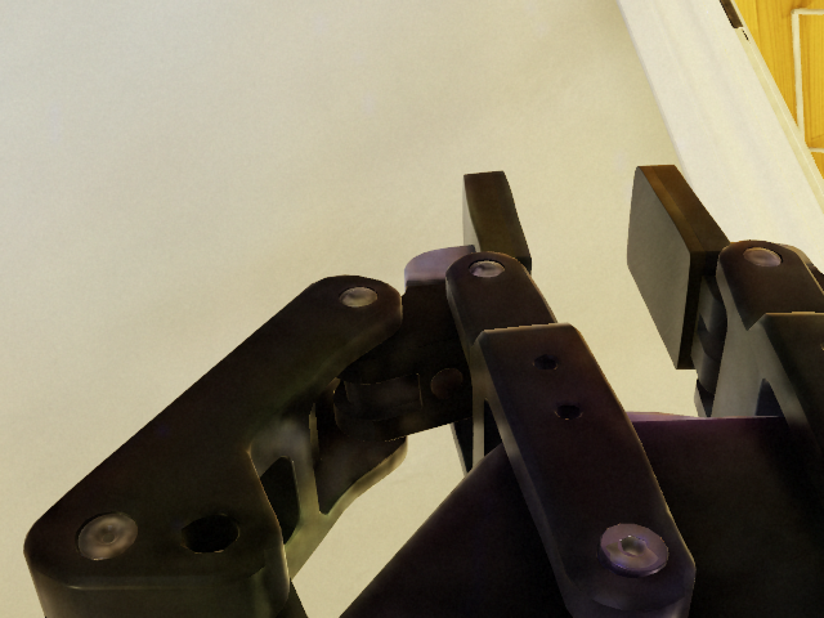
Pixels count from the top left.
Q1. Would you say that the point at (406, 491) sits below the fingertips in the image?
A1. yes

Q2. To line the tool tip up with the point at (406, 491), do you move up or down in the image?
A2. down

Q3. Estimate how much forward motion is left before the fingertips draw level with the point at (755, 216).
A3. about 325 millimeters

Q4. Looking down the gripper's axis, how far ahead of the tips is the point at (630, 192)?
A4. about 386 millimeters

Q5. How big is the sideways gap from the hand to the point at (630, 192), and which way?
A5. right by 124 millimeters

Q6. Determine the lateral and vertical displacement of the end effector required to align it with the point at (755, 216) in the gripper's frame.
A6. right by 184 millimeters; down by 151 millimeters

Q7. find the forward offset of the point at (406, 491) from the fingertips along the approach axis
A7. about 267 millimeters

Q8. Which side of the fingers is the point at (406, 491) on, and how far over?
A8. left by 28 millimeters

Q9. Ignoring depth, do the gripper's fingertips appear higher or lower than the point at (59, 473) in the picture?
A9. higher

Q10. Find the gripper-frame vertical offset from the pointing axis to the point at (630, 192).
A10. down by 161 millimeters

